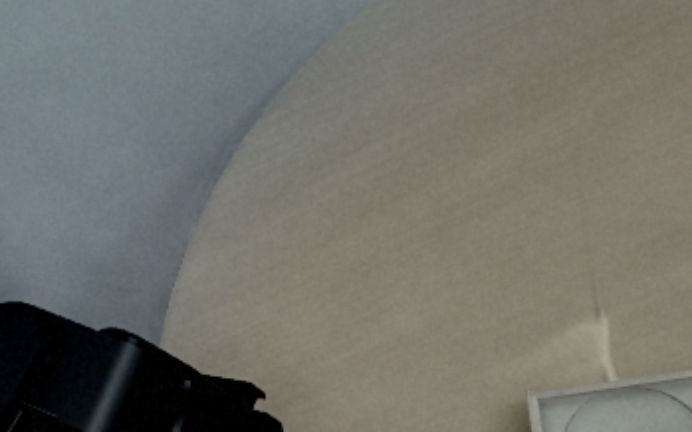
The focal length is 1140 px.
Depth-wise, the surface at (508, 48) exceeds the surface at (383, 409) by 16.8cm.
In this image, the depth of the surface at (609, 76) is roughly 108.3cm.
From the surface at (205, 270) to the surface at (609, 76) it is 41.7cm.
